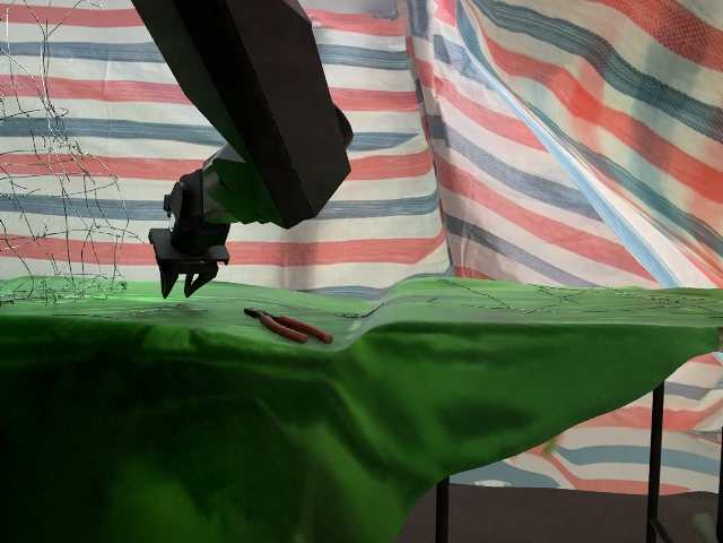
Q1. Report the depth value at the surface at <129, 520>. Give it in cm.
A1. 83.8

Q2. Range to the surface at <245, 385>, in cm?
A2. 86.3

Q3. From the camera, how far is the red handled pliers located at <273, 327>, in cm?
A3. 92.5

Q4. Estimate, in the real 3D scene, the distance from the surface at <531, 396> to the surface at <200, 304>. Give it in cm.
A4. 50.3

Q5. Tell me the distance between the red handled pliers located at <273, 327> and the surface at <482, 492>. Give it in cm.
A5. 102.6

